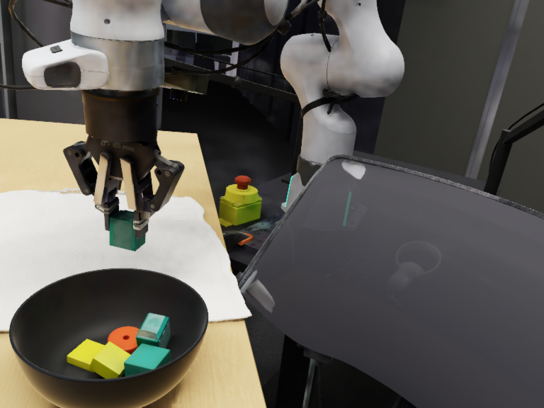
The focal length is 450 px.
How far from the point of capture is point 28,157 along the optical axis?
1.011 meters

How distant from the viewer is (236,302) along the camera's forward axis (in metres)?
0.576

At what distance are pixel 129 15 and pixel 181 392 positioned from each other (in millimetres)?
352

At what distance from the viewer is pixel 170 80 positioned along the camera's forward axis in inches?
20.01

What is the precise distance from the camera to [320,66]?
87.4 centimetres

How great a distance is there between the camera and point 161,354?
429 millimetres

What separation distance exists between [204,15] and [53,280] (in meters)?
0.372

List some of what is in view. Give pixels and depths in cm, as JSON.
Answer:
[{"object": "teal-green block", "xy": [156, 331], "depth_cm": 44.8}, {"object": "green block", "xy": [127, 239], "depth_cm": 54.5}]

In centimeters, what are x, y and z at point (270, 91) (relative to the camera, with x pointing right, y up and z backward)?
(-0.5, 30.4, -122.3)

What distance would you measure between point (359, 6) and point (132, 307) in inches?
25.05

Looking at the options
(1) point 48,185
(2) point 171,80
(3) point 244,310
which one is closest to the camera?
(2) point 171,80

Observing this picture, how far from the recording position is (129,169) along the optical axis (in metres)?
0.490

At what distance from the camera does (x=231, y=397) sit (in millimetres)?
432

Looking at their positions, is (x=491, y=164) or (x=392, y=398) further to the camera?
(x=392, y=398)

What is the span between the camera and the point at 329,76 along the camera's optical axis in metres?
0.874

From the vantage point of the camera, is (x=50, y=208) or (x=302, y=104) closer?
(x=50, y=208)

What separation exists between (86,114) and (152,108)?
6.7 cm

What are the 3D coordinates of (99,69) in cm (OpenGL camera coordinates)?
(-15.9, 12.4, -41.9)
